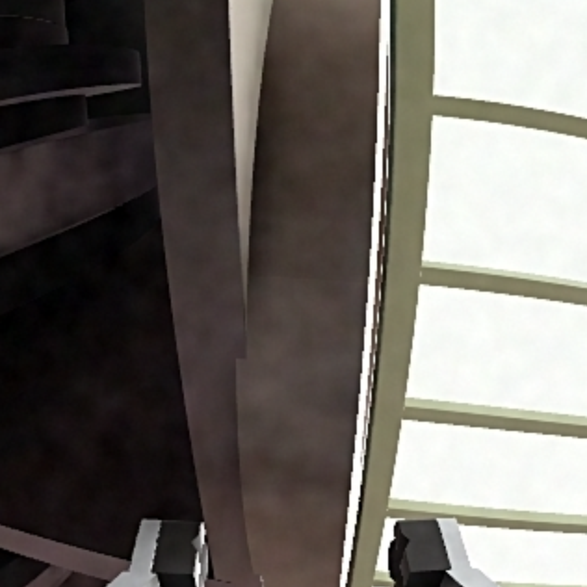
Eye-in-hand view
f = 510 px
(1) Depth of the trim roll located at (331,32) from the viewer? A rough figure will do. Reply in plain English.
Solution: 11 centimeters from the camera.
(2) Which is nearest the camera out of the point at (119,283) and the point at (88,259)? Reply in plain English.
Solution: Closer: the point at (88,259)
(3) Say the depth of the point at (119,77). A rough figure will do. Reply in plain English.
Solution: Around 24 centimeters.
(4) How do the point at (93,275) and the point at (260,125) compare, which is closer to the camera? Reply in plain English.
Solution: The point at (260,125) is nearer.
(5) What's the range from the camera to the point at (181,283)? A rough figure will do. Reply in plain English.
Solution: Depth: 11 centimeters.
